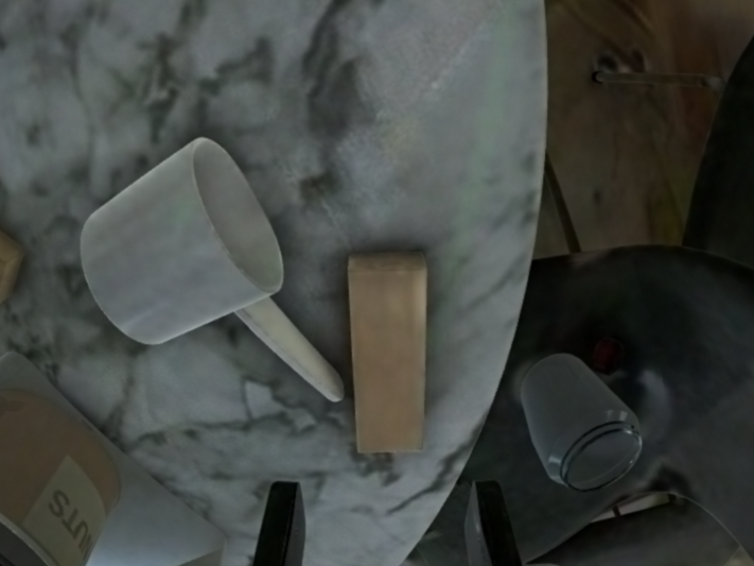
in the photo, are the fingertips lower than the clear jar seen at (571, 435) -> Yes
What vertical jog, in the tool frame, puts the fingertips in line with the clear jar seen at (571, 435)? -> Down: 195 millimeters
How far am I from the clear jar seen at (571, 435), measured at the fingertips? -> About 349 millimeters
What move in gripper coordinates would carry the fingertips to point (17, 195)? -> Left: 138 millimeters, up: 65 millimeters and forward: 68 millimeters
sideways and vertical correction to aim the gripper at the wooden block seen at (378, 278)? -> Left: 1 millimeter, up: 40 millimeters
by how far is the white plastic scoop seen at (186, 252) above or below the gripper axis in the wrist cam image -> Up: 61 millimeters
